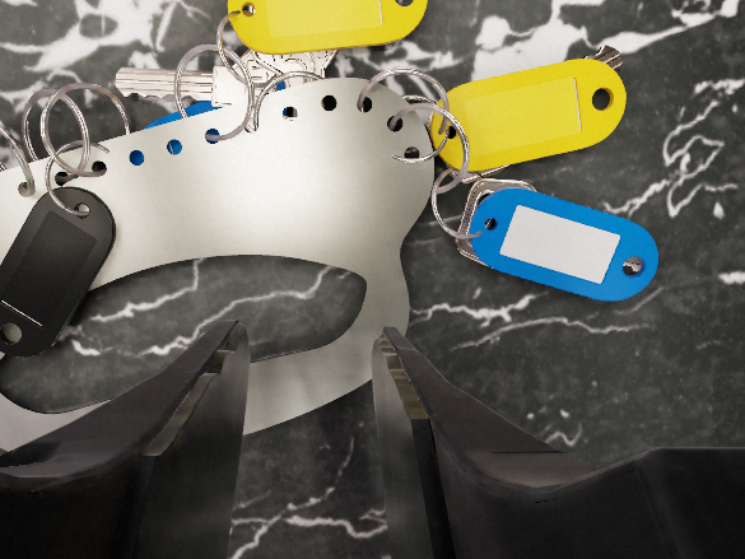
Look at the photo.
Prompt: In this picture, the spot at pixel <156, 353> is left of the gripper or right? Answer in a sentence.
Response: The lateral correction needed for the spot at pixel <156, 353> is to the left.

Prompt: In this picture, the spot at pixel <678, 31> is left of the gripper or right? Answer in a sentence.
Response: The lateral correction needed for the spot at pixel <678, 31> is to the right.

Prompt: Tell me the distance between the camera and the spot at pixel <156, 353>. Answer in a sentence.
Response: The range from the camera to the spot at pixel <156, 353> is 182 millimeters.

